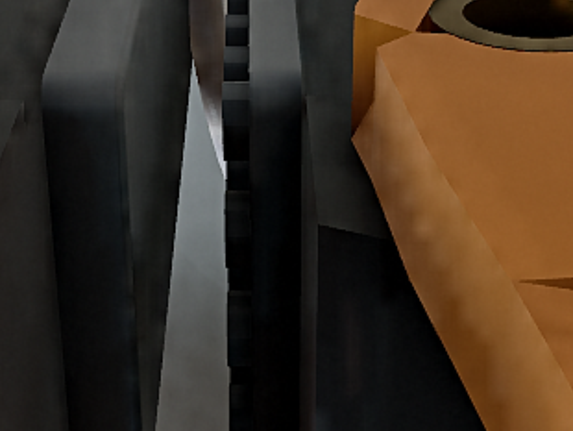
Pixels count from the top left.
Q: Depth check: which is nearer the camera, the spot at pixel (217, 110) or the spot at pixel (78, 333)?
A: The spot at pixel (78, 333) is closer to the camera.
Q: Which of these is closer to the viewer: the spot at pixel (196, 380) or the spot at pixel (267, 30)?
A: The spot at pixel (267, 30).
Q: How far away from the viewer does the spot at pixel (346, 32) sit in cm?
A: The camera is 5.2 cm from the spot at pixel (346, 32).
